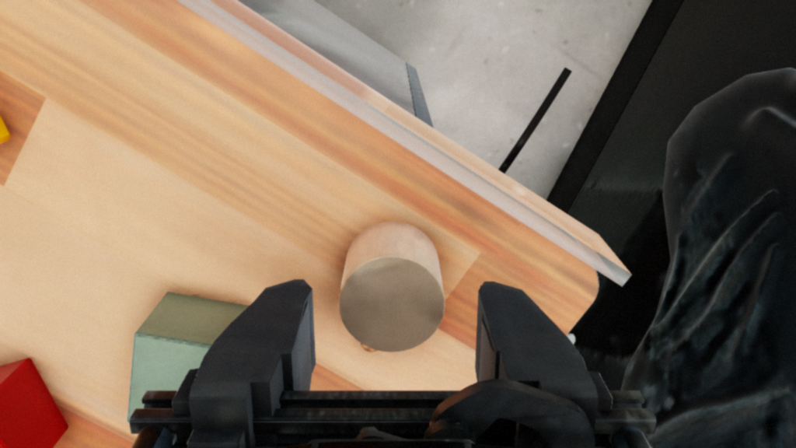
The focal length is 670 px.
Input: How far is the natural wood cylinder beyond where the jaws currently end, along the gripper axis? Answer in centimetres.
Output: roughly 0.9 centimetres
Input: To grab the surface at (x=144, y=303), do I steer left or right?
Output: left
Input: Right or left: which way to slide the gripper toward the surface at (x=134, y=83)?
Output: left
Input: how far do my fingers have to go to hit the surface at (x=10, y=138), each way
Answer in centimetres.
Output: 11.3 centimetres left; 4.0 centimetres up; 3.8 centimetres forward
Input: Where does the surface at (x=134, y=83) lie vertically with respect to the gripper's line of approach, according to the wrist camera? Answer in centimetres.
Output: 5.6 centimetres up
